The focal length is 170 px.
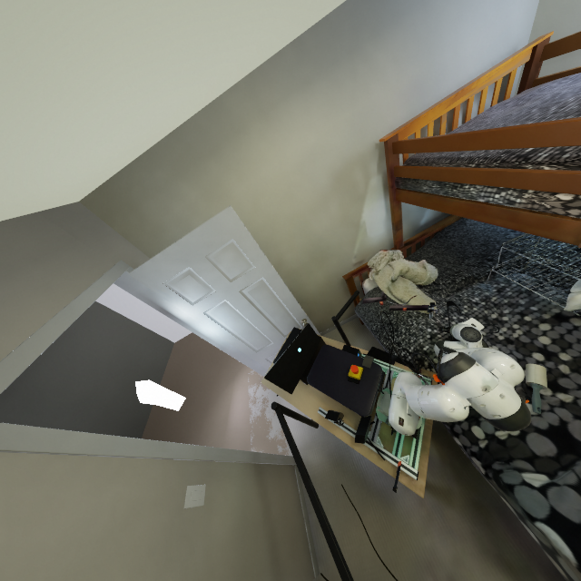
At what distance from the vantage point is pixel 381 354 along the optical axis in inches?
49.59

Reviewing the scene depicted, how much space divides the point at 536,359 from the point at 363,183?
151.6 cm

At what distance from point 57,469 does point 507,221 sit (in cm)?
197.6

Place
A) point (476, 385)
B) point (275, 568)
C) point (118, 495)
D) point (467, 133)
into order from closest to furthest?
point (476, 385), point (118, 495), point (467, 133), point (275, 568)

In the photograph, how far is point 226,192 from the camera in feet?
4.020

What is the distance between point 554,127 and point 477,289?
1.023 meters

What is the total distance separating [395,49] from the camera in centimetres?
101.3

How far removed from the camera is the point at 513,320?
3.493 ft

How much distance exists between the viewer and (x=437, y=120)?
127.5cm

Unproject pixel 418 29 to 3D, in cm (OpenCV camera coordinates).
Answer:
(73.1, -149.6, 98.9)

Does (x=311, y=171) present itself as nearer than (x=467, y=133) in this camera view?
No

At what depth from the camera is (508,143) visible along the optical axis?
2.207 ft

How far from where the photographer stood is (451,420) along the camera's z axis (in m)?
0.536

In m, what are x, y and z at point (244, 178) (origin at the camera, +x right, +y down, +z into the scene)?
(-0.319, -0.781, 1.201)

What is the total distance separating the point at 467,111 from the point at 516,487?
2103 mm

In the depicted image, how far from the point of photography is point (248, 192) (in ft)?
4.124

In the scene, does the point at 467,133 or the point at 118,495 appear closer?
the point at 118,495
